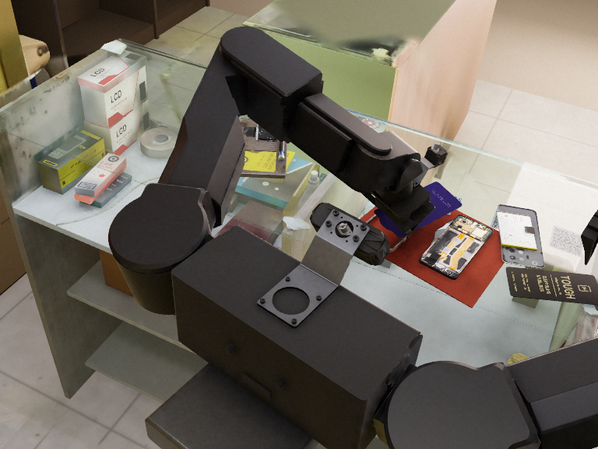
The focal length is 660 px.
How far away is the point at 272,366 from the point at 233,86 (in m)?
0.481

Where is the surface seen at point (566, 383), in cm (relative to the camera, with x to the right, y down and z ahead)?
(25.3, 15.0, 63.0)

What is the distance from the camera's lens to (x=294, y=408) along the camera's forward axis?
71.0cm

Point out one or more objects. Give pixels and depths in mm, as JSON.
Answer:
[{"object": "black screen guard card", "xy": [542, 287], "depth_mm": 1125}, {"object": "grey phone back cover", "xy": [505, 252], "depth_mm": 1183}, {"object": "white battery", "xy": [509, 224], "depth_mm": 1233}, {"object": "red mat", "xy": [475, 286], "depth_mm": 1118}]

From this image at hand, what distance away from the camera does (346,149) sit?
94.3 centimetres

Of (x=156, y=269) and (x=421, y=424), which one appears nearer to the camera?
(x=421, y=424)

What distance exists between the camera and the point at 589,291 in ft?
3.685

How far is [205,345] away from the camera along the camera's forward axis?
767mm

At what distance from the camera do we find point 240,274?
28.92 inches

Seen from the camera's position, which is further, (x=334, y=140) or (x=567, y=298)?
(x=567, y=298)

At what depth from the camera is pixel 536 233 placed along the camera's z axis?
4.029 feet

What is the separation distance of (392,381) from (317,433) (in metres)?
0.110

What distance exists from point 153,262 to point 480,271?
24.24 inches

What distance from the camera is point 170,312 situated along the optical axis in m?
0.831

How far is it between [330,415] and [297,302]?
0.120 meters

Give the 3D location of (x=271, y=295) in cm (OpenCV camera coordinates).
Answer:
(-3.0, 7.5, 71.0)

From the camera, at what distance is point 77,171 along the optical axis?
161.9 centimetres

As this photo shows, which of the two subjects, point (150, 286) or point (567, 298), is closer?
point (150, 286)
